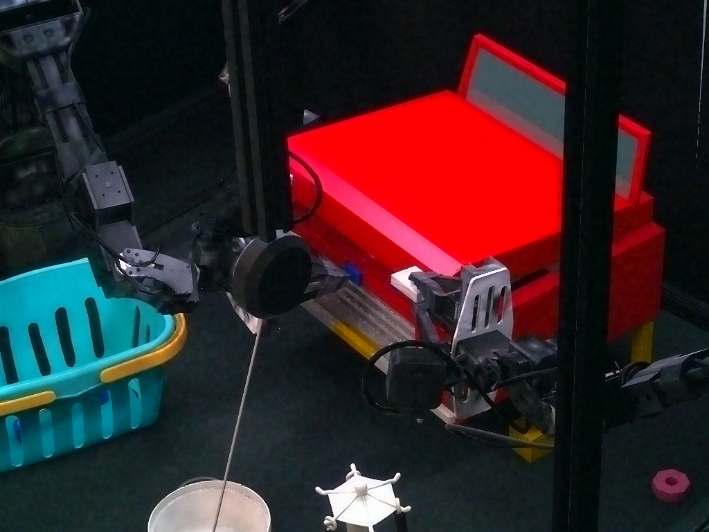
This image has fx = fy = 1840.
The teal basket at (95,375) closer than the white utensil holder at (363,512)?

No.

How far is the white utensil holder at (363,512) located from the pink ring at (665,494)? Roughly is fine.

It's about 40 cm.

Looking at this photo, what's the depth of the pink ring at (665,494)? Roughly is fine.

Approximately 181 cm.

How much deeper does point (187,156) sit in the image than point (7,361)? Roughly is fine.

Estimated 33 cm.

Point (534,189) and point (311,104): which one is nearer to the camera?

Point (534,189) is the nearer one.

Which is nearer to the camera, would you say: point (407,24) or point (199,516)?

Point (199,516) is nearer the lens.

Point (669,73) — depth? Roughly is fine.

Maybe 192 cm.

